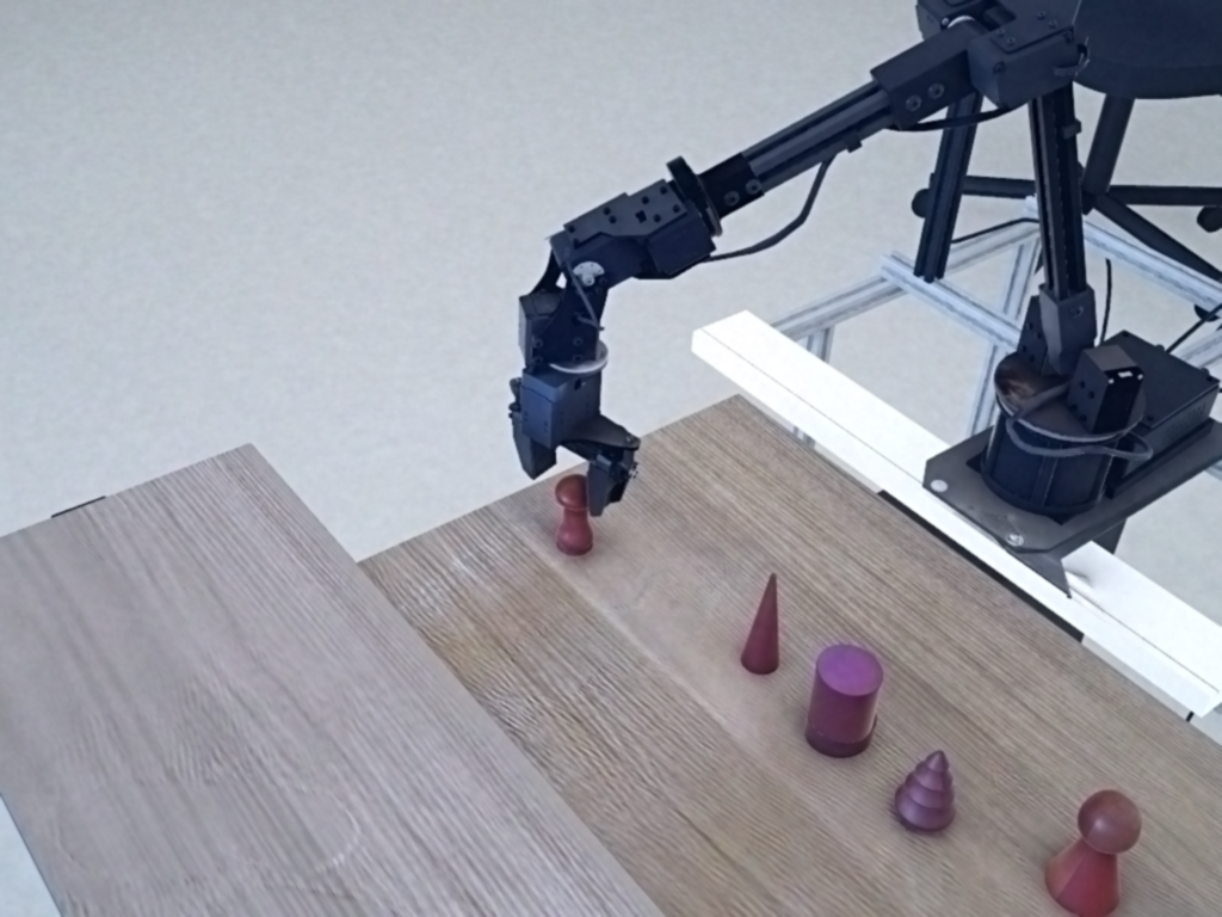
As seen in the photo, which lies farther from the camera: the red knob-headed peg at (571, 540) or the purple-topped cylinder at (835, 675)?
Answer:
The red knob-headed peg.
Determine whether the purple-topped cylinder at (835, 675) is narrower than 0.086 meters.
Answer:
Yep.
Which of the two, the smooth pointed cone at (764, 650) or the red pawn at (1069, 879), is further from the camera?
Answer:
The smooth pointed cone.
I need the length of the purple-topped cylinder at (835, 675).
Answer:
~0.055 meters.
